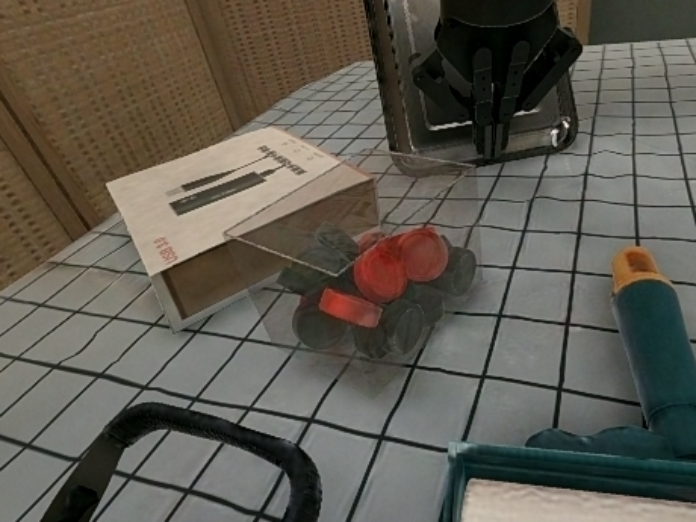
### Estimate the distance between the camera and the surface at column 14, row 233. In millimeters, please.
From the lens, the surface at column 14, row 233 is about 737 millimeters away.

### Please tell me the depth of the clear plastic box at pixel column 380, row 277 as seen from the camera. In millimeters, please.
The estimated depth of the clear plastic box at pixel column 380, row 277 from the camera is 212 millimeters.

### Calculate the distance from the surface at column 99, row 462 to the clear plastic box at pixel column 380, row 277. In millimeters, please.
A string stretched from the surface at column 99, row 462 to the clear plastic box at pixel column 380, row 277 would measure 123 millimeters.

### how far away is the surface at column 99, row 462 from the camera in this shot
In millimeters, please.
The surface at column 99, row 462 sits 159 millimeters from the camera.

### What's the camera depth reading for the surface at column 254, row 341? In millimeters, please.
The scene depth at the surface at column 254, row 341 is 297 millimeters.

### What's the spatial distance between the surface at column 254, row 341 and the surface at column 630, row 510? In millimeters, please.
As the crow flies, the surface at column 254, row 341 to the surface at column 630, row 510 is 225 millimeters.

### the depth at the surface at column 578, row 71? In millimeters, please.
Along the camera's viewing axis, the surface at column 578, row 71 is 616 millimeters out.

